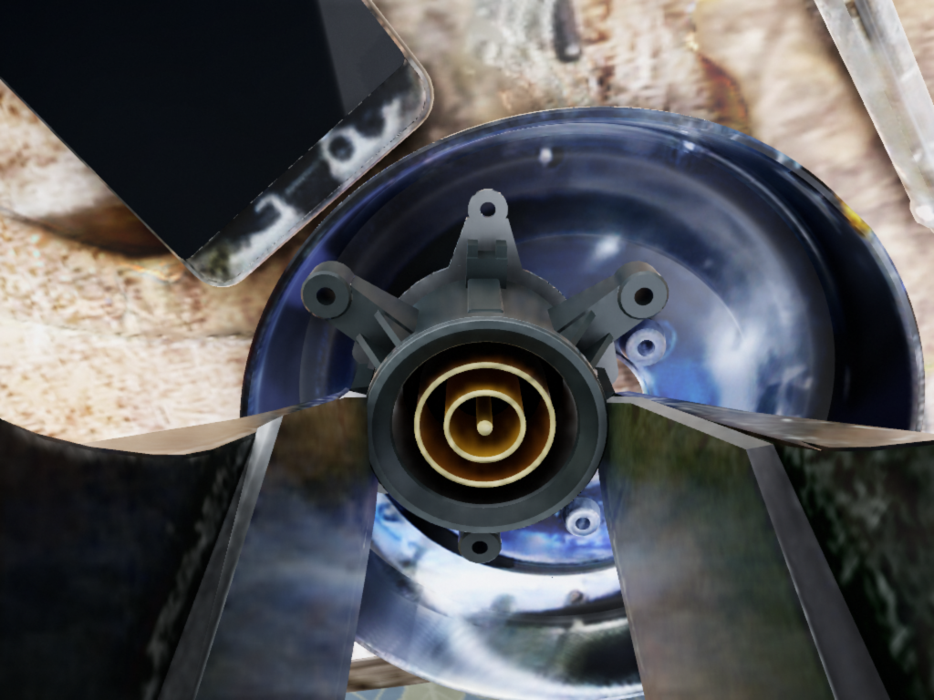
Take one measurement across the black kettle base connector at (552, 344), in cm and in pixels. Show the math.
True span ≈ 4.9 cm
Endpoints: (367, 429), (668, 292)
Apparent span = √((668 - 367)² + (429 - 292)²) = 331 px
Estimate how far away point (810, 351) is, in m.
0.175
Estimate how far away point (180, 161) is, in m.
0.153
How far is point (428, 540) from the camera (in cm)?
19.8
